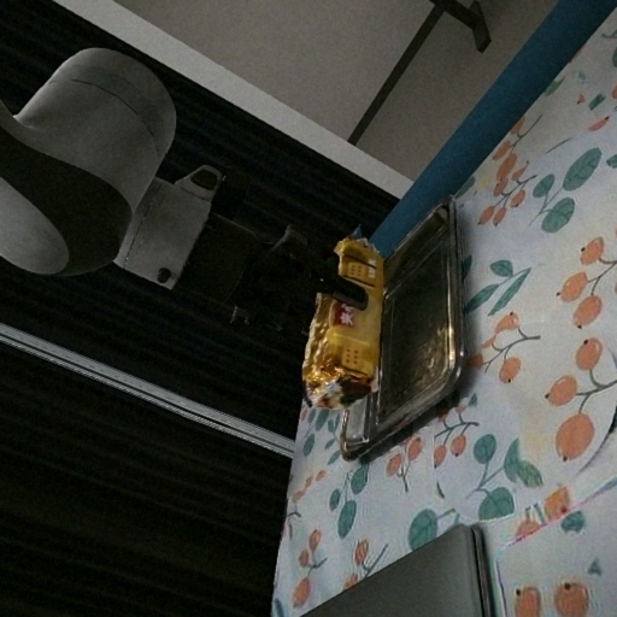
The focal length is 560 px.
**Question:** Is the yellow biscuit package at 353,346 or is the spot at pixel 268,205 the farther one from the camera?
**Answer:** The spot at pixel 268,205.

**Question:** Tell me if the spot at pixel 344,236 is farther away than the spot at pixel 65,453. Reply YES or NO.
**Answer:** YES.

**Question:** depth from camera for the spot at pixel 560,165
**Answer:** ~44.9 centimeters.

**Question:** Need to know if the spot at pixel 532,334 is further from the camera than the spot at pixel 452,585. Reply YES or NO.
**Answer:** YES.

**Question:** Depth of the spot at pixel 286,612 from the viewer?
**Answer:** ~55.5 centimeters.

